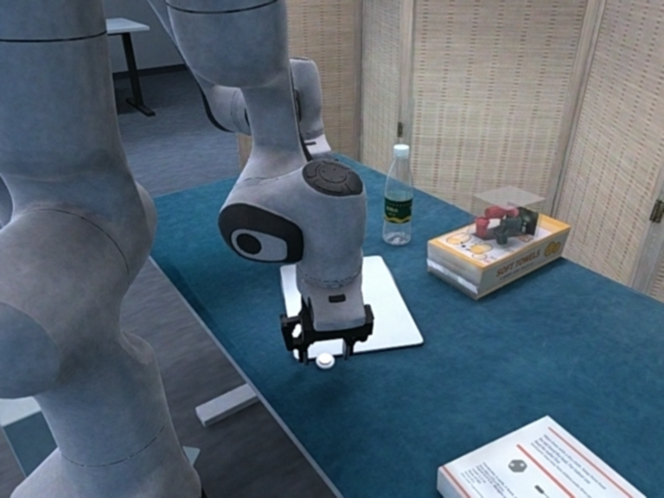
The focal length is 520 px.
Question: distance from the clear water bottle at (393, 201) to the clear plastic box at (513, 211)? A rough figure will do.
Answer: Roughly 25cm

Question: distance from point (440, 266) to point (634, 271)? A rough figure will do.
Answer: Roughly 52cm

Question: distance from point (112, 451) to point (79, 123)? A rough figure will do.
Answer: Roughly 31cm

Question: distance from point (539, 150) to point (450, 169)? A rough figure will do.
Answer: Roughly 27cm

Question: the depth at the clear plastic box at (513, 211)? A rough figure will do.
Answer: Roughly 96cm

